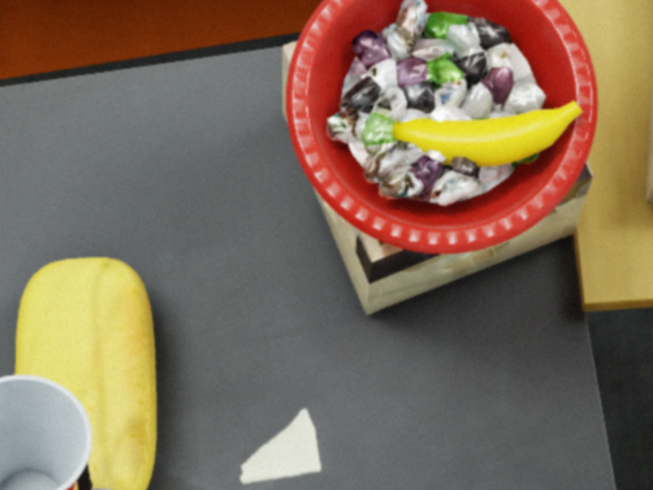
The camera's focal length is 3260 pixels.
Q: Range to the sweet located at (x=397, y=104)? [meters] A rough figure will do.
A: 1.8 m
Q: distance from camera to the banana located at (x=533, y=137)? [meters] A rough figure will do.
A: 1.8 m
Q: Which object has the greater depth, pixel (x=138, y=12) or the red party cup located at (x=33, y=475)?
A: Pixel (x=138, y=12)
